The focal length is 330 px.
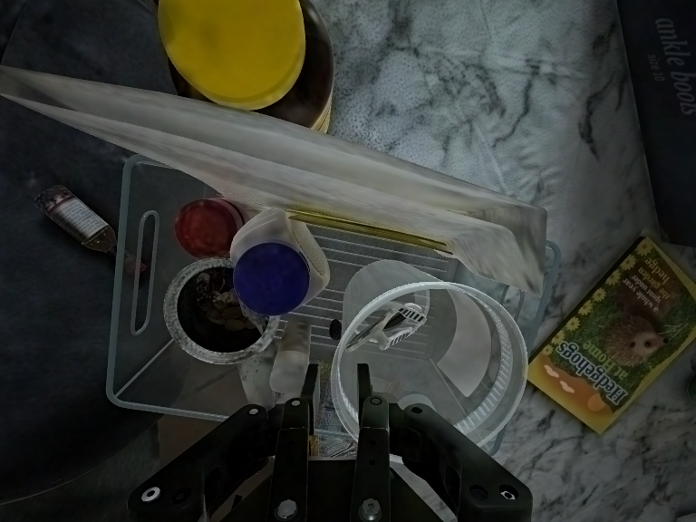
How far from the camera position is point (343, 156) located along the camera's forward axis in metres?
0.092

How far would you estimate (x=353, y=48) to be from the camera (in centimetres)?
27.9

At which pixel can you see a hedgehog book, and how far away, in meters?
(647, 321), 0.346 meters

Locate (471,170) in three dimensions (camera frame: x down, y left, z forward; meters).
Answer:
(-0.084, -0.115, 0.308)

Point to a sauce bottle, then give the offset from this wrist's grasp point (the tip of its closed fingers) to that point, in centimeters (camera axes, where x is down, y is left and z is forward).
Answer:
(101, 233), offset (-11.6, 39.5, 33.3)

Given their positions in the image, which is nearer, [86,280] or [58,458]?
[58,458]

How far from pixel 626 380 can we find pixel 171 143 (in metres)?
0.471

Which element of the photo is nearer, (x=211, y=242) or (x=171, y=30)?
(x=171, y=30)

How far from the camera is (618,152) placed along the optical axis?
31.5 centimetres

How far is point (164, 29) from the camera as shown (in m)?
0.129

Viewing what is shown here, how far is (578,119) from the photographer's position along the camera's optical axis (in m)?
0.305

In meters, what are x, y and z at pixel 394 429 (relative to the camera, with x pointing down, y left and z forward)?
(0.075, -0.021, 0.148)

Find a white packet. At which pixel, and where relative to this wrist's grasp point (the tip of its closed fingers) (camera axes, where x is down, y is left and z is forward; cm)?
(373,179), offset (-10.1, -1.5, -8.0)

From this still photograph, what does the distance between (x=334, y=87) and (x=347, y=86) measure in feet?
0.036

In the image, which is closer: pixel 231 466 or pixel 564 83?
pixel 231 466

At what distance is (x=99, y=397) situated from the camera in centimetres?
40.3

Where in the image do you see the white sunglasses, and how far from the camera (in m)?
[377, 329], 0.218 m

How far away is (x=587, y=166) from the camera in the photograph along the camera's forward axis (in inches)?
12.40

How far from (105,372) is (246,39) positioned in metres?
0.484

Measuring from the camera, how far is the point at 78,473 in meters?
0.326

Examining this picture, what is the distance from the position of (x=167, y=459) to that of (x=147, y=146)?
4.718 feet

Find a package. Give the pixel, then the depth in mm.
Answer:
(356, 230), 154 mm
